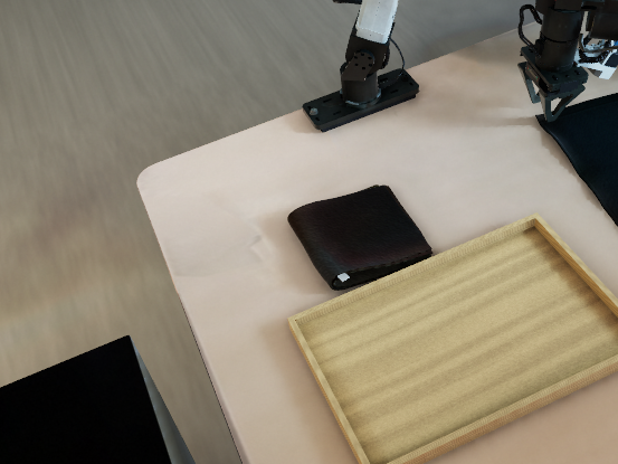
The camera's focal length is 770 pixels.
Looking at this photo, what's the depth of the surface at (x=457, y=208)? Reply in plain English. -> Looks like 45.7 inches.
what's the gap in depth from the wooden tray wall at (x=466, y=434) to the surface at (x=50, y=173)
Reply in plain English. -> The gap is 62.4 inches.
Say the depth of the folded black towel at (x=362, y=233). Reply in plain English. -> The camera is 44.1 inches from the folded black towel at (x=362, y=233).
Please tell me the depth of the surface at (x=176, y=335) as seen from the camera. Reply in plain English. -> It's roughly 78.2 inches from the lens.
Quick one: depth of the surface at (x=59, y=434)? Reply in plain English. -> Roughly 39.9 inches.
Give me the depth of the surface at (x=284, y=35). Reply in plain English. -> Somewhere near 112.1 inches.
